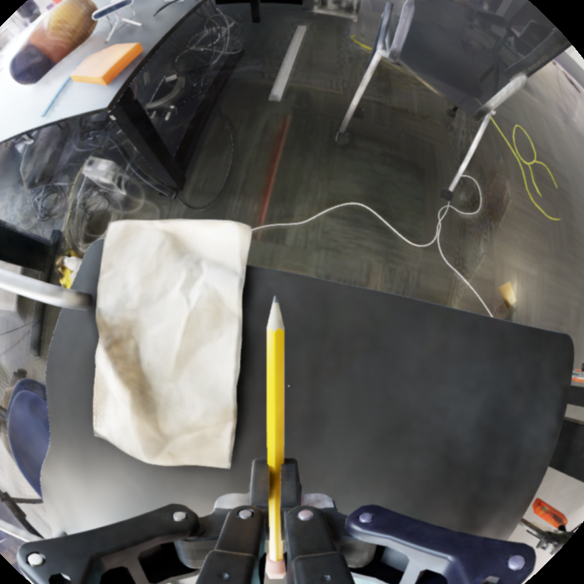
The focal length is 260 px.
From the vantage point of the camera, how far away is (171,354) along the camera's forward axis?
0.492 feet

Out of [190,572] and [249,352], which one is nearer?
[190,572]

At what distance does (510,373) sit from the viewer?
0.163 meters

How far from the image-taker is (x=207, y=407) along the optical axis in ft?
0.475

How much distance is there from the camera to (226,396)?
0.491 ft

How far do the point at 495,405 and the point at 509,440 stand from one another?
5.0 centimetres

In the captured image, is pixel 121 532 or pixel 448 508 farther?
pixel 448 508

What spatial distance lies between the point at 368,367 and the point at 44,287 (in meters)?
0.220

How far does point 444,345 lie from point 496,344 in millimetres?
56

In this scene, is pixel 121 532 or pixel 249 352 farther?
pixel 249 352

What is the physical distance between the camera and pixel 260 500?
71 millimetres

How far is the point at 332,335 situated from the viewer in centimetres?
16.3

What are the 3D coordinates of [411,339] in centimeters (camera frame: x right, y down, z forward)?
(8.1, 3.2, 16.4)

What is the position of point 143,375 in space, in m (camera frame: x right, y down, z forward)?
(-0.096, 0.055, 0.147)

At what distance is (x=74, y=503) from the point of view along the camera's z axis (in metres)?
0.132

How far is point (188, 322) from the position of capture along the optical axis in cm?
15.1

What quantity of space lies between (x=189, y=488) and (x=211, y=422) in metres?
0.068
